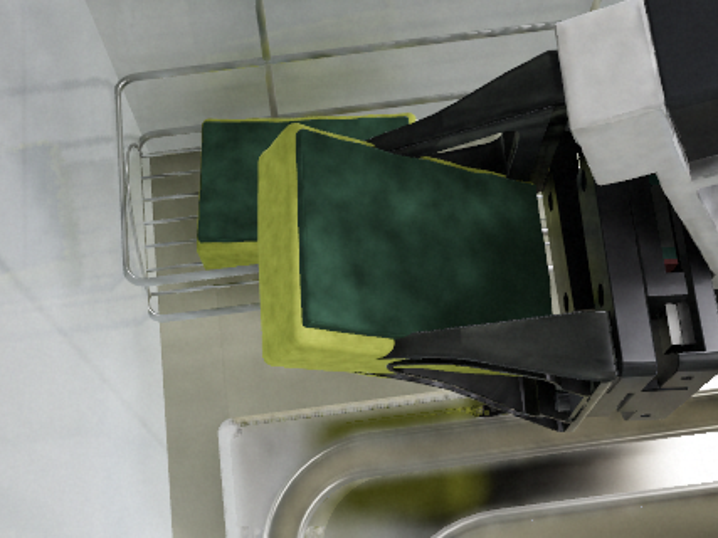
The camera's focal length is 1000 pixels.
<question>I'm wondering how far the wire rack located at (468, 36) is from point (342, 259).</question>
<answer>18.3 cm.</answer>
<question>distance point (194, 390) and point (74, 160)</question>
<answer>15.0 cm.</answer>
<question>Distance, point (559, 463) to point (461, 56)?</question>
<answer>18.8 cm.</answer>
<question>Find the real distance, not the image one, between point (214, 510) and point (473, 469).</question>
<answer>11.5 cm.</answer>
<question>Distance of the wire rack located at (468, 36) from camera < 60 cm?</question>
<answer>Yes.</answer>
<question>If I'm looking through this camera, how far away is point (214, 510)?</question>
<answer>42.8 cm.</answer>
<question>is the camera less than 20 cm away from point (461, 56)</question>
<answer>No.</answer>
